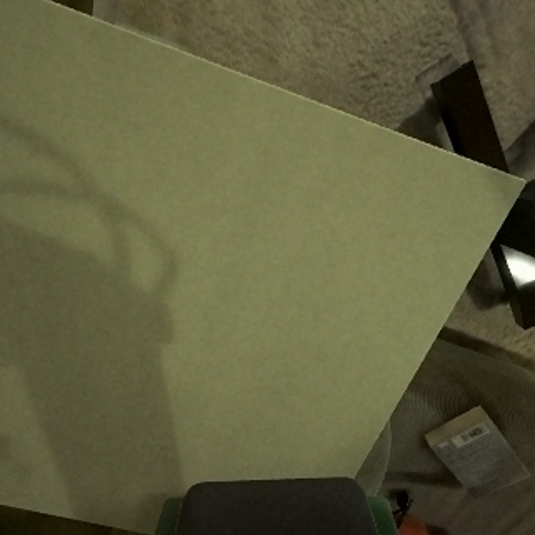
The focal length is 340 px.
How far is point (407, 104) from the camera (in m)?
0.761
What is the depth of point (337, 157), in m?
0.131
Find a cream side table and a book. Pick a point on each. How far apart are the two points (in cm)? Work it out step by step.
Cream side table: pixel (165, 319), depth ≈ 15.9 cm
Book: pixel (480, 470), depth ≈ 60.9 cm
Offset in the image plane ≈ 50.3 cm
Depth offset = 60.9 - 15.9 = 45.0 cm
Total distance = sqrt(offset in the image plane^2 + depth offset^2) = sqrt(50.3^2 + 45.0^2) = 67.5 cm
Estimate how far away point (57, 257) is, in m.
0.147
